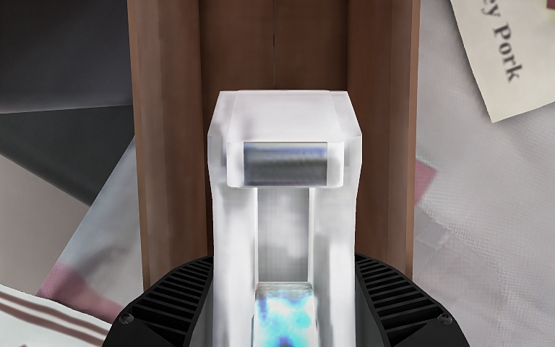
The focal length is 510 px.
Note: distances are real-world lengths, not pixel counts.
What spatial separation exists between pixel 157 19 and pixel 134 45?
0.054 meters

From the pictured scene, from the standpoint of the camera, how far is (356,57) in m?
0.316

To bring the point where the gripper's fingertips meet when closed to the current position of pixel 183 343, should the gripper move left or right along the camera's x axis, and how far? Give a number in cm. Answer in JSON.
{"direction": "left", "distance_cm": 2.8}

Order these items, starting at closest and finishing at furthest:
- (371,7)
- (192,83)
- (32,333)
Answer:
(371,7) < (192,83) < (32,333)

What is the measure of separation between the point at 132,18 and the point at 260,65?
0.188 m

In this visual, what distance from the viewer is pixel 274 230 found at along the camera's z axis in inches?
7.40

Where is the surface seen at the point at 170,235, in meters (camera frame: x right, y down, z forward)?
(-0.050, 0.029, 0.240)

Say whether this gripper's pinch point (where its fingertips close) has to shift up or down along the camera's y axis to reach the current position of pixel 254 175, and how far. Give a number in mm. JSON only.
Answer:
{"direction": "up", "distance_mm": 39}

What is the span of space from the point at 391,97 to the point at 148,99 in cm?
10.3

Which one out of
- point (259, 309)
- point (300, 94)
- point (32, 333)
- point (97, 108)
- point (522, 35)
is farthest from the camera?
point (97, 108)

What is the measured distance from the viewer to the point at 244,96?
0.562 ft

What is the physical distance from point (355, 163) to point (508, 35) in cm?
26.0

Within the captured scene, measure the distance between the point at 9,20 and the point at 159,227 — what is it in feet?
0.374

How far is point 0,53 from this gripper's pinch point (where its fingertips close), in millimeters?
164

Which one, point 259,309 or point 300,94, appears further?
point 300,94

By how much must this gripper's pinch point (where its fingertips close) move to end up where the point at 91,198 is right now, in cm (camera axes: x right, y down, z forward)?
(-23.0, -0.9, 44.0)

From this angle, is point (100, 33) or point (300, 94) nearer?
point (300, 94)

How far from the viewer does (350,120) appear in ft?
0.509

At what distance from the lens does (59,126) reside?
2.004 feet

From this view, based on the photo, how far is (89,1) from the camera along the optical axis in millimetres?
290

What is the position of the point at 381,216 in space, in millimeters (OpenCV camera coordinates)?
(51, 21, 251)

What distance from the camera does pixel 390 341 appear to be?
0.141m

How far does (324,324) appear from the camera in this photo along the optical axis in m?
0.157

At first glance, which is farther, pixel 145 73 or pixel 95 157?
pixel 95 157

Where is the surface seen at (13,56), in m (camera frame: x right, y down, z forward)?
(-0.126, -0.056, 0.246)

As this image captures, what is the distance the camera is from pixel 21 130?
0.611m

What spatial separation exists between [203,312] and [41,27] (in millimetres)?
180
